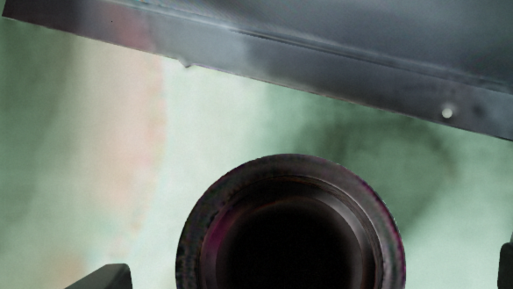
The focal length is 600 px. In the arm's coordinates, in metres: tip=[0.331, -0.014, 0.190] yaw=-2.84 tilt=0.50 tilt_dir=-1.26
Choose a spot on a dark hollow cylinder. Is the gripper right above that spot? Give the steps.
Dark hollow cylinder: at (298, 242)
Where the gripper would land: (298, 276)
Gap right in the picture ~ 0.000 m
Gap up in the picture ~ 0.011 m
Picture right, in the arm's axes = (cos(yaw), sin(yaw)) = (cos(-2.84), sin(-2.84)) = (-0.955, -0.297)
Picture up, in the arm's axes = (-sin(yaw), cos(yaw)) = (0.297, -0.955)
Move = gap right * picture right + gap up * picture up = 0.000 * (-0.955, -0.297) + 0.011 * (0.297, -0.955) = (0.003, -0.011) m
New position = tip + move = (0.331, -0.014) + (0.003, -0.011) = (0.334, -0.025) m
Distance to move = sqrt(0.003**2 + (-0.011)**2) = 0.011 m
Lined up (within 0.02 m)? 0.011 < 0.02, so yes
